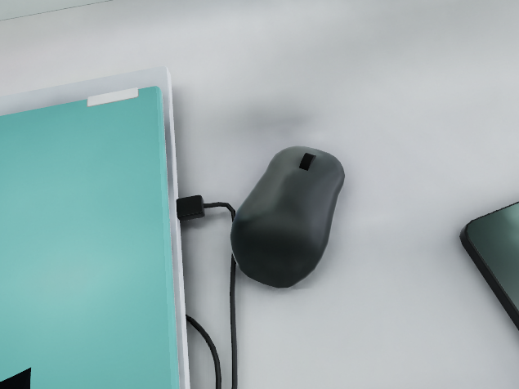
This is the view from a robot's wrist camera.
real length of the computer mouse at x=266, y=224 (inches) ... 4
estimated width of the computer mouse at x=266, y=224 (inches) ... 2
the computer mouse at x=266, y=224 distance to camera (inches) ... 8
